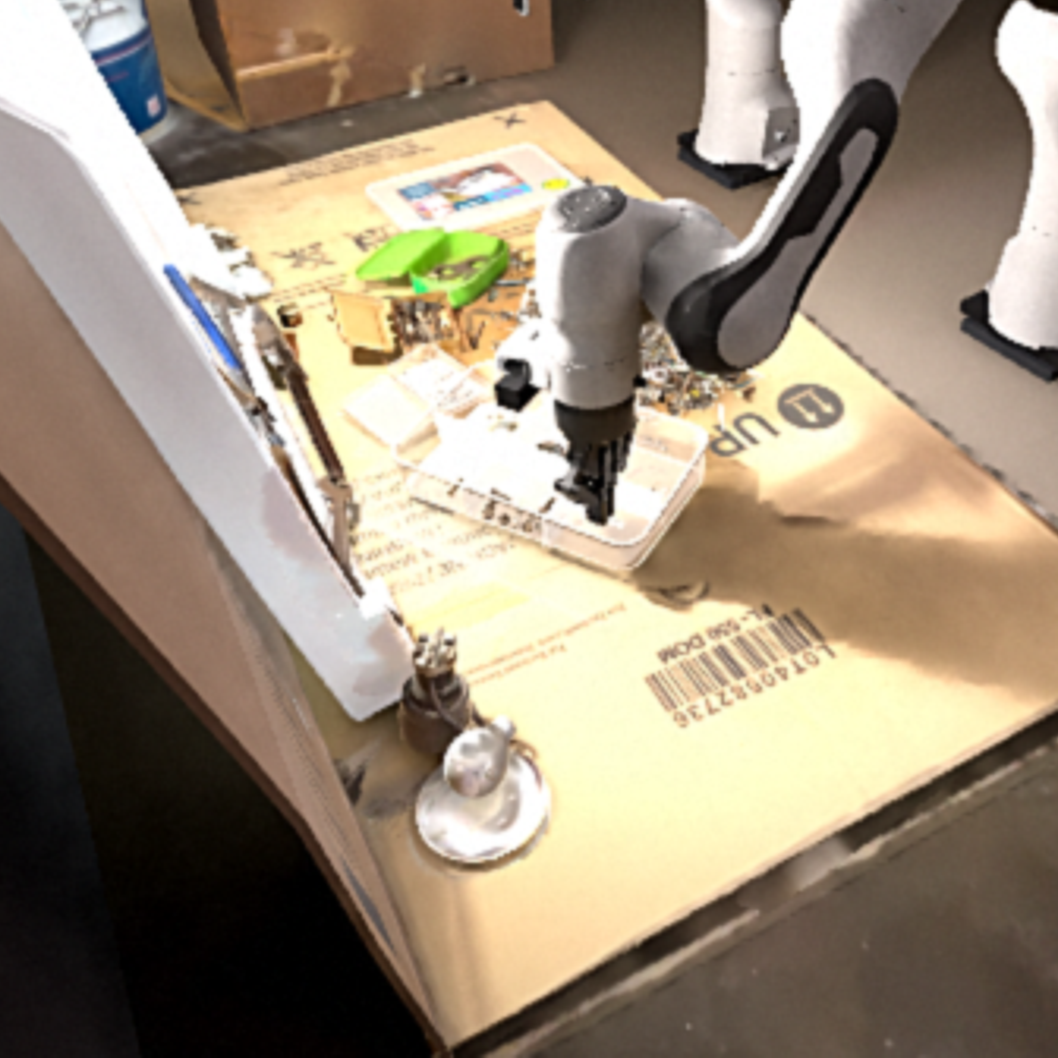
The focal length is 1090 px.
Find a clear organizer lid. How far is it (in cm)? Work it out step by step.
Position in the image: (511, 171)
Edges: (388, 215), (566, 168)
Size in pixels = √((566 − 388)² + (215 − 168)²) = 184 px
Actual size ≈ 29.4 cm
Distance from the camera = focal length × actual size / size in pixels = 1090 × 29.4 / 184 = 174.2 cm
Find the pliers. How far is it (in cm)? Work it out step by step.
Position in the image: (266, 414)
Edges: (165, 264), (277, 443)
Size in pixels = √((277 − 165)² + (443 − 264)²) = 211 px
Actual size ≈ 21.1 cm
Distance from the camera = focal length × actual size / size in pixels = 1090 × 21.1 / 211 = 109.0 cm
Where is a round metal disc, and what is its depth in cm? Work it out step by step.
Position in the image: (517, 795)
Edges: (415, 824), (547, 795)
Size in pixels = √((547 − 415)² + (824 − 795)²) = 135 px
Actual size ≈ 10.4 cm
Distance from the camera = focal length × actual size / size in pixels = 1090 × 10.4 / 135 = 84.0 cm
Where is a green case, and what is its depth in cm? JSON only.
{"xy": [426, 247], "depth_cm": 147.6}
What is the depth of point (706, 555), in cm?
107.8
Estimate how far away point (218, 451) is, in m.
0.713
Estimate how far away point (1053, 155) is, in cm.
120.2
